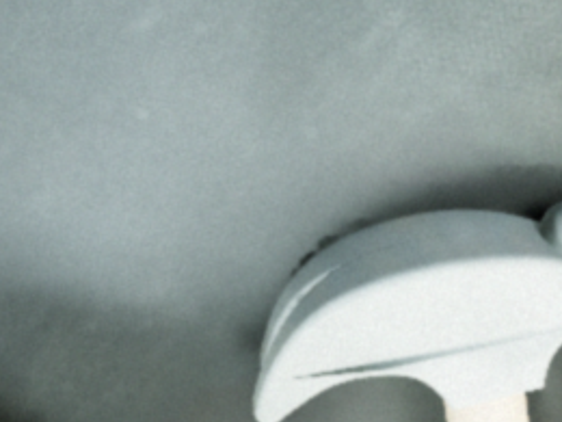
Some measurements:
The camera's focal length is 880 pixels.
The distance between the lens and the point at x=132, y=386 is 193 mm.
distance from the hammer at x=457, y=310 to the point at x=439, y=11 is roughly 54 mm
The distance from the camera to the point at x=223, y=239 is 181 mm.
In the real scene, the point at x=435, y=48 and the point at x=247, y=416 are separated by 88 mm, point to point.
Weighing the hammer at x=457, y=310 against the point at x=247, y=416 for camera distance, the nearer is the hammer at x=457, y=310.
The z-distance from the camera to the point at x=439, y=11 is 167 mm.
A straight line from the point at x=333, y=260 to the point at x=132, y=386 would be 56 mm long.
